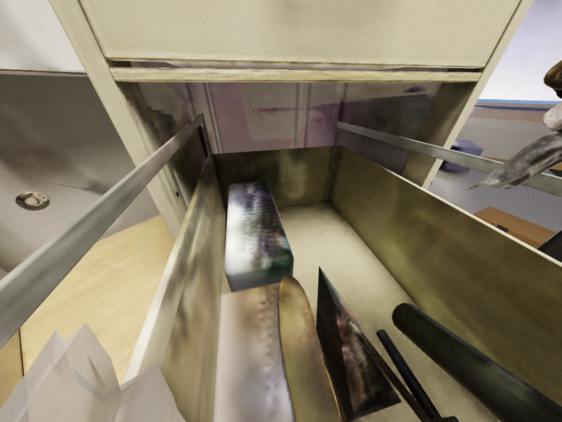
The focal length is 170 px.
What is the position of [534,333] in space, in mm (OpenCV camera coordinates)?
(238, 115, 161)

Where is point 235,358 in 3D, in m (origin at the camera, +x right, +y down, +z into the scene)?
(-0.035, 0.111, 0.129)

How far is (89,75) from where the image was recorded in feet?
0.407

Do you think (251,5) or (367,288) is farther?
(367,288)

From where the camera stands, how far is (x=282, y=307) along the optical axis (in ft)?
0.495

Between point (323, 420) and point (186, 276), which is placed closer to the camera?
point (323, 420)

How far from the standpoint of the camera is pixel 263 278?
0.713 feet

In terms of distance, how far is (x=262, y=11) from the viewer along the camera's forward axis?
0.124 metres

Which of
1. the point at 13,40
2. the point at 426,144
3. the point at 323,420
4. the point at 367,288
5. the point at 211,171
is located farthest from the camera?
the point at 13,40

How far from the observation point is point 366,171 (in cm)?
35.5

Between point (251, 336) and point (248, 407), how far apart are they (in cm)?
3.9

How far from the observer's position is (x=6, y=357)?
30.9 centimetres

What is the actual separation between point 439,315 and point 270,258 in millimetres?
260

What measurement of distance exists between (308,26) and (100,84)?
165 mm

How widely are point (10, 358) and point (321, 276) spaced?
59.5cm

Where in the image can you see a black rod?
[457, 355]

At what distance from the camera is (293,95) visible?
0.769 m

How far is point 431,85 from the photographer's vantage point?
0.244m
